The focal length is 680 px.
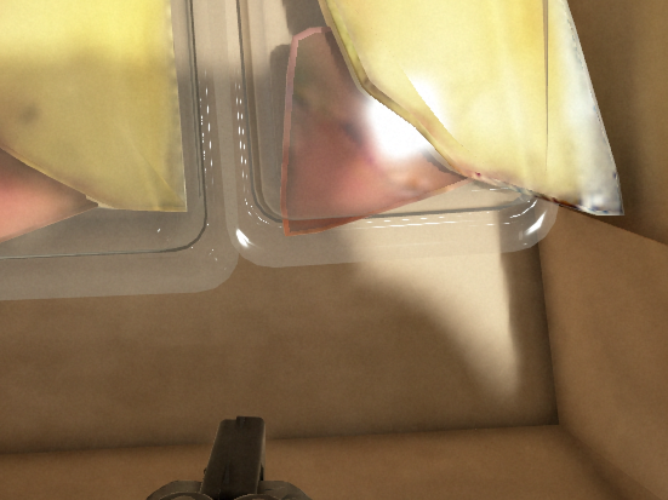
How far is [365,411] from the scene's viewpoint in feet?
0.775

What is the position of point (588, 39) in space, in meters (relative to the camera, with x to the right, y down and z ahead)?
(0.072, -0.060, 0.199)

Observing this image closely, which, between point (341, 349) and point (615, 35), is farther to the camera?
point (341, 349)

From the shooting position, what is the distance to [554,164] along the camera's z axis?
0.562 feet

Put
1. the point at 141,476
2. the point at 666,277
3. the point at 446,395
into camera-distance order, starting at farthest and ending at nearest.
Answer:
the point at 446,395, the point at 141,476, the point at 666,277

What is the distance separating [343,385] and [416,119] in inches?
4.20

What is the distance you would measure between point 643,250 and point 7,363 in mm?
197

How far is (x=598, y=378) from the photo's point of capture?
0.648 ft

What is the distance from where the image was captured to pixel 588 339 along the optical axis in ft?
0.654

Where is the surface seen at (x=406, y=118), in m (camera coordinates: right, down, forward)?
(0.017, -0.031, 0.162)

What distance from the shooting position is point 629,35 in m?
0.175

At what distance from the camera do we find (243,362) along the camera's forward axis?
0.755 ft

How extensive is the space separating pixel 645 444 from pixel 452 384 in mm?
72

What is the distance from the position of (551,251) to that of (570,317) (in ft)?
0.070

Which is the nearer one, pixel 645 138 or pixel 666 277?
pixel 666 277

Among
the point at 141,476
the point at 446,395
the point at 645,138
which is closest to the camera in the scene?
the point at 645,138

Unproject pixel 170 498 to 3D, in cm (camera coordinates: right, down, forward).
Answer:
(-2.9, 4.5, 12.0)

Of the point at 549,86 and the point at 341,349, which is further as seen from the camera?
the point at 341,349

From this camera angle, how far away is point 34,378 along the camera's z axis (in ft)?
0.744

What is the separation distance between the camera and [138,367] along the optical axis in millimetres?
228

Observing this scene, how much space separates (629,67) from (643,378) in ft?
0.252

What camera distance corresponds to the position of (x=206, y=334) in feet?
0.746
